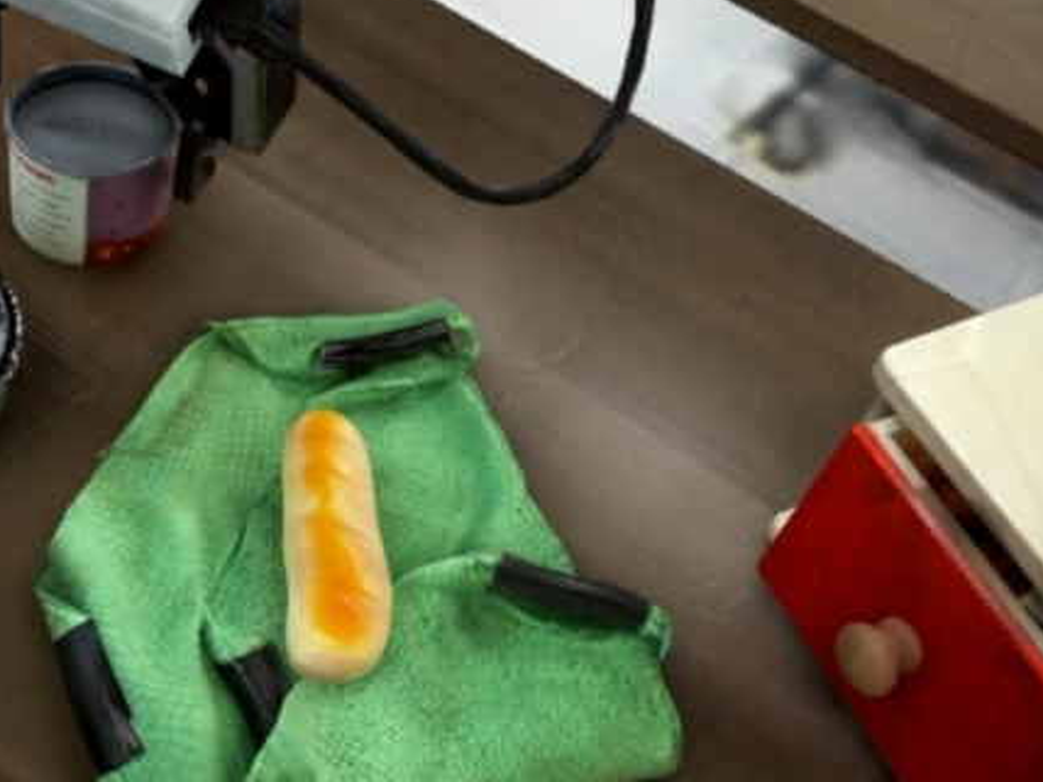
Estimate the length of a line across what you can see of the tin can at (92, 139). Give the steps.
True span ≈ 8.0 cm
Edges: (92, 61), (92, 266)
Span in the image = 266 - 61 = 205 px
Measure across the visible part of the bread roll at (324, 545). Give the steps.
True span ≈ 3.2 cm
Edges: (283, 547), (380, 544)
Span in the image = √((380 - 283)² + (547 - 544)²) = 97 px
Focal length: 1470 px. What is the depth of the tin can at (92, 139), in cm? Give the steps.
Depth = focal length × true span / span in the image = 1470 × 8.0 / 205 = 57.4 cm
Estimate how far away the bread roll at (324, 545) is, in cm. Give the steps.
Depth = focal length × true span / span in the image = 1470 × 3.2 / 97 = 48.5 cm
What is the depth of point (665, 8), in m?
1.959
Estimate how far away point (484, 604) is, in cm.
49.6
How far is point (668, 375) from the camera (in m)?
0.601
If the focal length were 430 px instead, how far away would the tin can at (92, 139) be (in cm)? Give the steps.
Depth = focal length × true span / span in the image = 430 × 8.0 / 205 = 16.8 cm
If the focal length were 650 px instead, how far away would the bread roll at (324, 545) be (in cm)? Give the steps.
Depth = focal length × true span / span in the image = 650 × 3.2 / 97 = 21.4 cm
